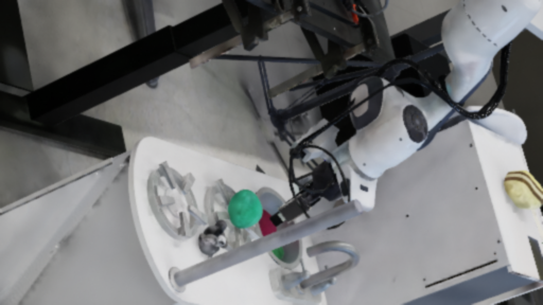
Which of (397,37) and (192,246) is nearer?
(192,246)

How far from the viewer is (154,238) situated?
244.6 centimetres

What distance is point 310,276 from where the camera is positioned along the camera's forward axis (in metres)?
2.764

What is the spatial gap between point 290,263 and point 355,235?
0.480ft

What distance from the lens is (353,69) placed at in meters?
4.265

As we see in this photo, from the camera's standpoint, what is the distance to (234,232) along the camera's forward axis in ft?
8.669

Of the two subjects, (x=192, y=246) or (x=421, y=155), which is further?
(x=421, y=155)

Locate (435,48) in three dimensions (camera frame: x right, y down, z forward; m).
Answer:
(0.405, -0.258, 3.674)

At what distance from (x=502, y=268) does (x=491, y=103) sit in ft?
1.006

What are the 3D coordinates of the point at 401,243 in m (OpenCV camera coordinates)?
(0.247, 0.172, 2.825)

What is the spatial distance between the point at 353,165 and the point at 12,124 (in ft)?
2.390

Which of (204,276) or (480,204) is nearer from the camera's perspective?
(204,276)

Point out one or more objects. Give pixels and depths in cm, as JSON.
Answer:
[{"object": "green plush", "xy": [249, 205], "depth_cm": 262.5}, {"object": "faucet handle", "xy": [290, 282], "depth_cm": 272.3}, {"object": "dark gray small plush", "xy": [209, 236], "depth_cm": 254.8}, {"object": "gray faucet spout", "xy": [312, 280], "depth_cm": 276.0}]

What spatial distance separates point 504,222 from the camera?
276.1 centimetres

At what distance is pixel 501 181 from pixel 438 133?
150mm

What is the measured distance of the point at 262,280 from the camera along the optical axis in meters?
2.703

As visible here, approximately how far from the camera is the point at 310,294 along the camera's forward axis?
280.5 cm

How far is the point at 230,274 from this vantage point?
2613 millimetres
